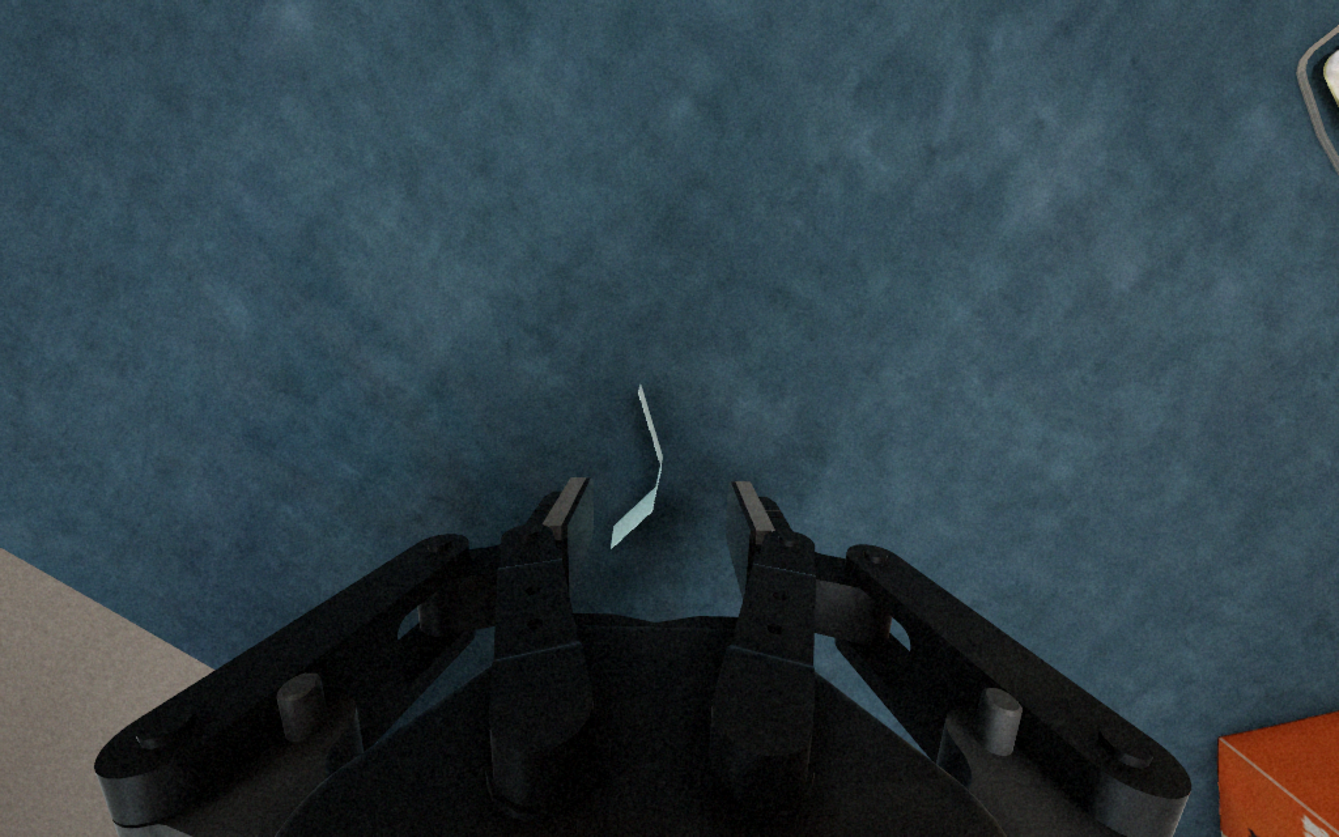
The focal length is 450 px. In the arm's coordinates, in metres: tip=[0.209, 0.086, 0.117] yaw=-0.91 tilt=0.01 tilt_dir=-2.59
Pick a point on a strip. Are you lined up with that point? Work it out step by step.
Strip: at (645, 506)
Going straight down, the gripper lands at: (661, 460)
Offset right in the picture ≈ -0.007 m
Offset up in the picture ≈ -0.019 m
Picture right, in the arm's axes = (cos(yaw), sin(yaw)) = (cos(-0.91), sin(-0.91)) = (0.614, -0.790)
Picture up, in the arm's axes = (-sin(yaw), cos(yaw)) = (0.790, 0.614)
Move = offset right × picture right + offset up × picture up = -0.007 × (0.614, -0.790) + (-0.019) × (0.790, 0.614) = (-0.019, -0.006) m
New position = tip + move = (0.209, 0.086) + (-0.019, -0.006) = (0.190, 0.080) m
Distance to move = √((-0.019)² + (-0.006)²) = 0.01992 m
Lined up (within 0.02 m)? 0.01992 < 0.02, so yes
